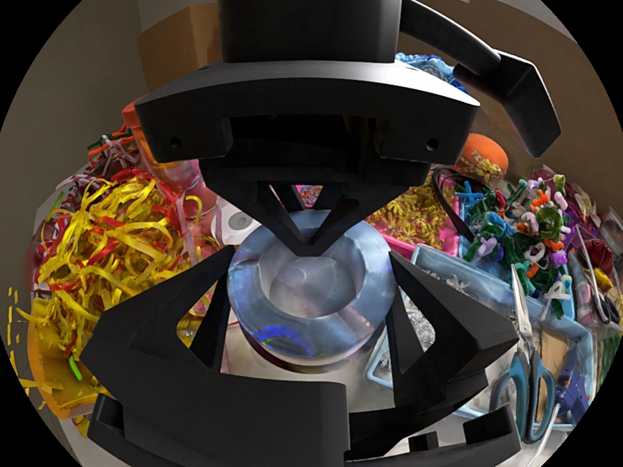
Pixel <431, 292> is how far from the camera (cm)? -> Its depth is about 6.4 cm.
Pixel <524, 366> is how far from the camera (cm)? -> Its depth is about 11.0 cm.
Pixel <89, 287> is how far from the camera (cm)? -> Its depth is about 13.4 cm.
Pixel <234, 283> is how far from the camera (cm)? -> Its depth is about 9.6 cm.
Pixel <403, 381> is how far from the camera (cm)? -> Its depth is about 7.6 cm.
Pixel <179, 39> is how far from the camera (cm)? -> Its depth is about 32.7 cm.
